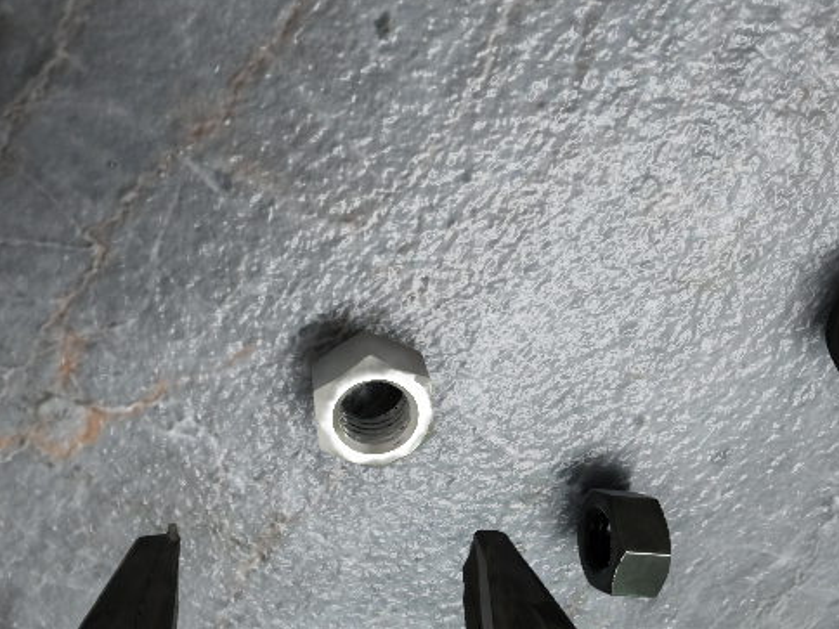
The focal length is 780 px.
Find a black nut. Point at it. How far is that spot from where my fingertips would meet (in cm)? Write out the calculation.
Where the fingertips would meet: pixel (329, 578), depth ≈ 10.2 cm
Black nut: pixel (630, 567), depth ≈ 16.5 cm
Ahead = object depth − fingertip depth = 16.5 − 10.2 = 6.3 cm
Right of the fingertips ≈ 6.2 cm
Down from the fingertips ≈ 2.4 cm
Total distance = √(ahead² + right² + down²) = √(6.3² + 6.2² + 2.4²) = 9.2 cm
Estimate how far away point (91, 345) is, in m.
0.161
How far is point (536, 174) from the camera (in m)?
0.154
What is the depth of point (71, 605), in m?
0.184
